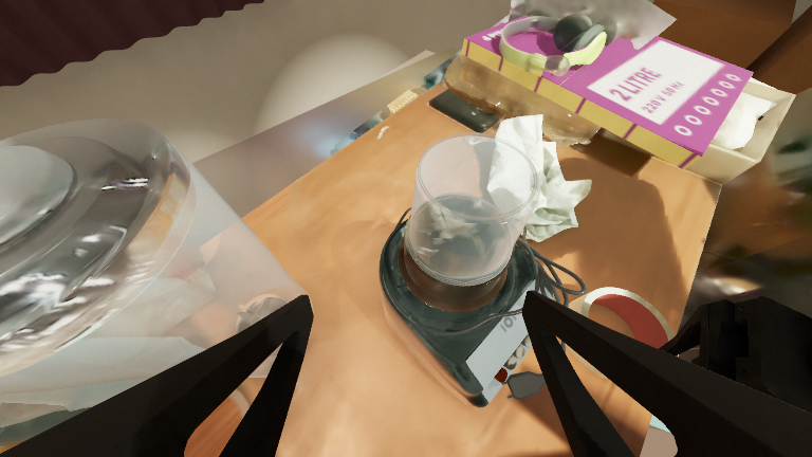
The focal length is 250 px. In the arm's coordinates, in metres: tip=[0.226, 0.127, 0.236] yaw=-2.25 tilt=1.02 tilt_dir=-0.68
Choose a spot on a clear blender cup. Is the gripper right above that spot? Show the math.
Clear blender cup: at (456, 182)
Going straight down, the gripper lands at: (415, 345)
Error right in the image ≈ 0.024 m
Error up in the image ≈ 0.063 m
Image right, in the arm's axes = (cos(yaw), sin(yaw)) = (cos(-2.25), sin(-2.25)) = (-0.628, -0.778)
Image up, in the arm's axes = (-sin(yaw), cos(yaw)) = (0.778, -0.628)
Move = error right · image right + error up · image up = 0.024 · (-0.628, -0.778) + 0.063 · (0.778, -0.628) = (0.034, -0.058) m
Goal = tip + move = (0.226, 0.127) + (0.034, -0.058) = (0.260, 0.069) m
Distance to move = √(0.034² + (-0.058)²) = 0.067 m
Lined up (within 0.02 m)? 0.067 ≥ 0.02, so no
